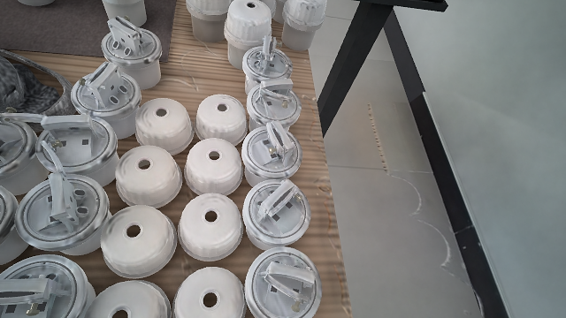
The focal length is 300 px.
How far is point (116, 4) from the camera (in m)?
0.31
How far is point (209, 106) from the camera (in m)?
0.26
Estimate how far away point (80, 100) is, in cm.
23.4
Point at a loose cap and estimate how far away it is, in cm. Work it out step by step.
Location: (166, 122)
Endpoints: (136, 116), (193, 134)
Size in the image = √((193 - 136)² + (134 - 116)²) = 60 px
Actual size ≈ 4.8 cm
Distance from the camera = focal length × actual size / size in the image = 300 × 4.8 / 60 = 24.0 cm
